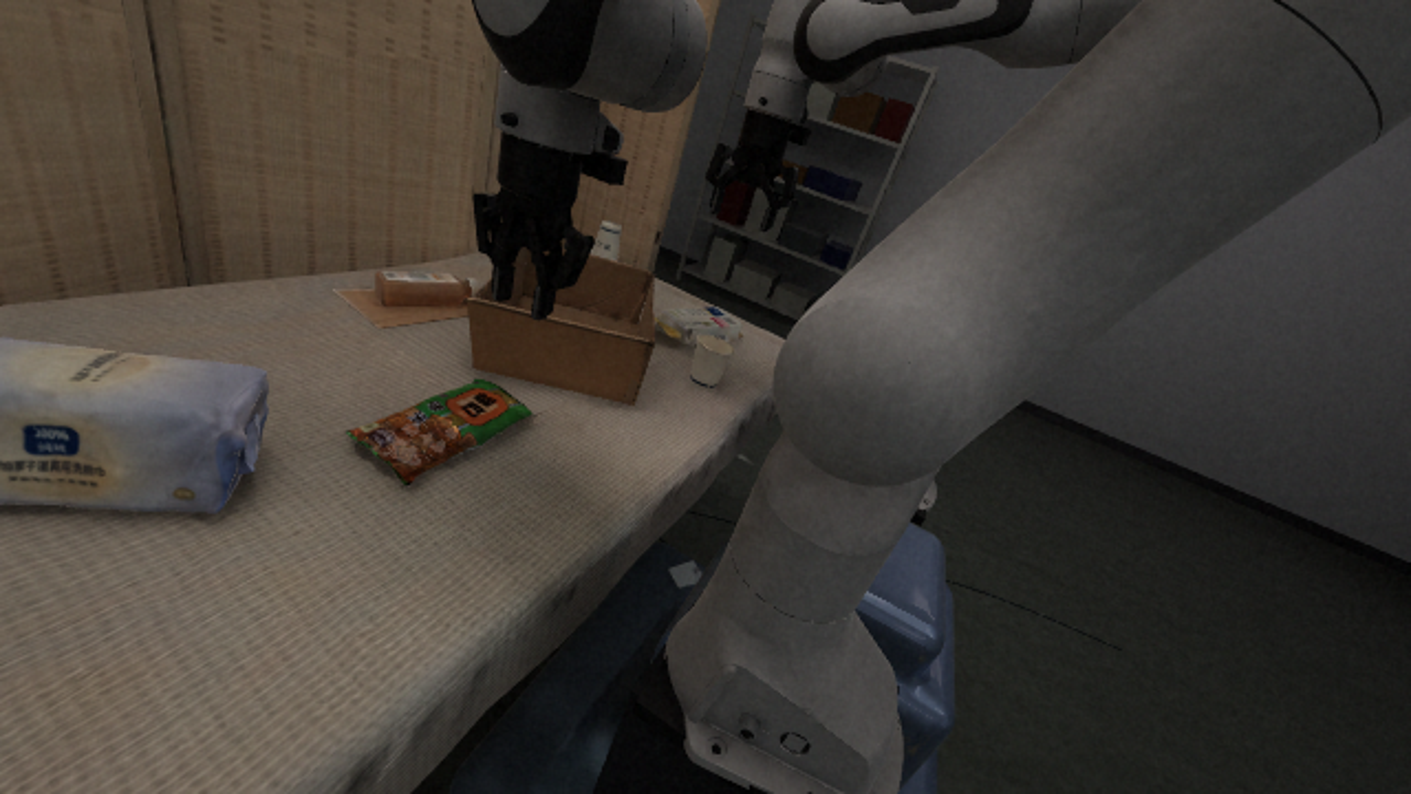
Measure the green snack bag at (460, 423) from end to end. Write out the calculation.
Actual span ≈ 18.6 cm
Endpoints: (377, 457), (518, 401)
Span in the image = √((518 - 377)² + (457 - 401)²) = 152 px
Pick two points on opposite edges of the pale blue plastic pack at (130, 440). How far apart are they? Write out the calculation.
Actual span ≈ 13.1 cm
Endpoints: (127, 509), (135, 355)
Span in the image = √((135 - 127)² + (509 - 355)²) = 154 px
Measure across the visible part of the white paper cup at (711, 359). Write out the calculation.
Actual span ≈ 10.6 cm
Endpoints: (706, 392), (716, 337)
Span in the image = √((716 - 706)² + (392 - 337)²) = 56 px
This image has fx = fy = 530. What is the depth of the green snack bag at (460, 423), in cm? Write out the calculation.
Depth = focal length × actual span / span in the image = 530 × 18.6 / 152 = 64.9 cm
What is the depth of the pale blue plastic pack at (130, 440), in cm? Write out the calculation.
Depth = focal length × actual span / span in the image = 530 × 13.1 / 154 = 45.1 cm
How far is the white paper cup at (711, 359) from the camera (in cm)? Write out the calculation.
Depth = focal length × actual span / span in the image = 530 × 10.6 / 56 = 100.3 cm
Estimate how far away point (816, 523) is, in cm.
34.7
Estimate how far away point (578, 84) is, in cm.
36.7
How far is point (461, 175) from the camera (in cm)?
110.9
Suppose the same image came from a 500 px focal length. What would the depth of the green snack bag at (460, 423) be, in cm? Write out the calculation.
Depth = focal length × actual span / span in the image = 500 × 18.6 / 152 = 61.2 cm
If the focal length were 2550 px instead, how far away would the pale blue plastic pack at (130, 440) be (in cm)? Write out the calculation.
Depth = focal length × actual span / span in the image = 2550 × 13.1 / 154 = 216.9 cm
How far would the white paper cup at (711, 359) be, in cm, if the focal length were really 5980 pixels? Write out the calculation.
Depth = focal length × actual span / span in the image = 5980 × 10.6 / 56 = 1131.9 cm
